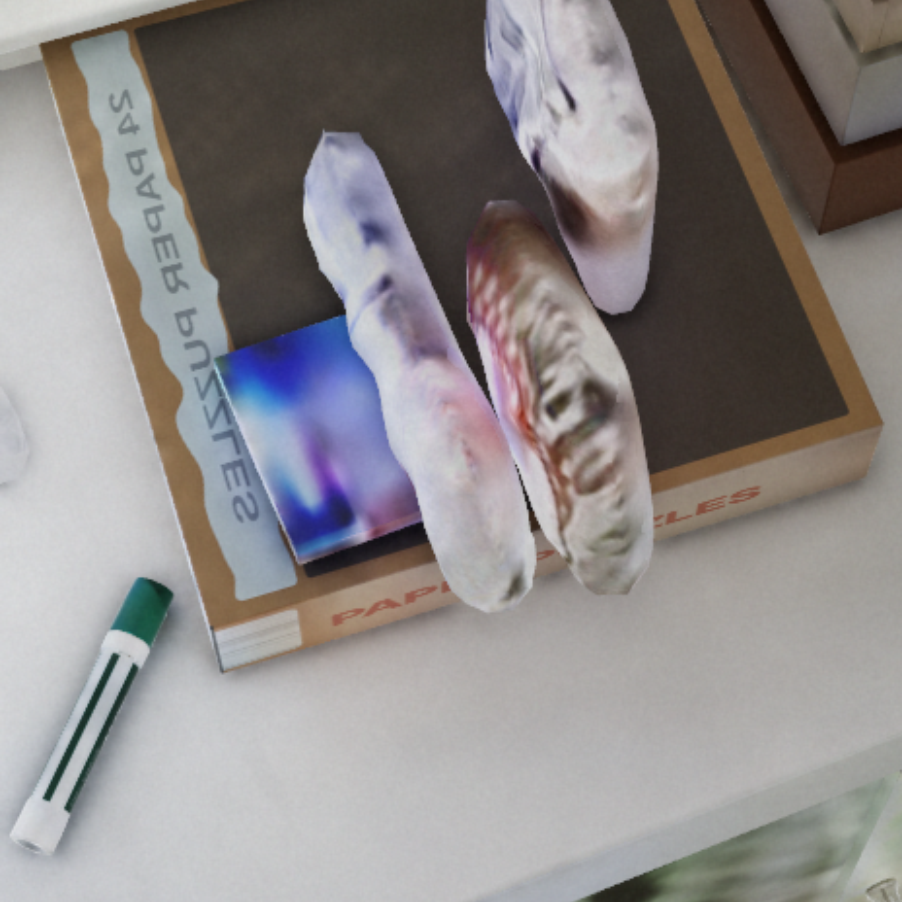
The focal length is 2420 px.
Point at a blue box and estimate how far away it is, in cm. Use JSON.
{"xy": [321, 401], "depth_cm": 99.2}
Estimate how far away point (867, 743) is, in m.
1.00
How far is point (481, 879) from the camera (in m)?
0.96
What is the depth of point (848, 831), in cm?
129.5
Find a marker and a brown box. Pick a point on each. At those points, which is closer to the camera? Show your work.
Marker: at (113, 661), depth ~ 98.1 cm
Brown box: at (864, 173), depth ~ 108.3 cm
Compare the depths: 98.1 < 108.3
Closer: marker
